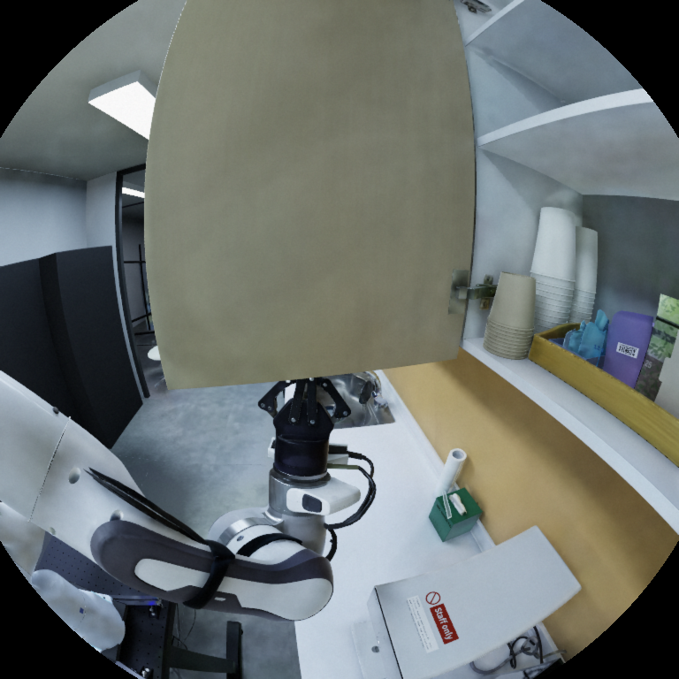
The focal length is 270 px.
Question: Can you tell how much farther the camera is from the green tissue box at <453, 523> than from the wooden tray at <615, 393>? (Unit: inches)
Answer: 17.5 inches

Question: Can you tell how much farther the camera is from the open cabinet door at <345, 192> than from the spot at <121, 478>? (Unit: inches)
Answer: 4.2 inches

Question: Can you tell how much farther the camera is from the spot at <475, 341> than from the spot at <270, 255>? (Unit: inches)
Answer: 4.2 inches

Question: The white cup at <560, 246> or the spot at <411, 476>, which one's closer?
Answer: the white cup at <560, 246>

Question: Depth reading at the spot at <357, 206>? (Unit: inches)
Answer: 10.6 inches

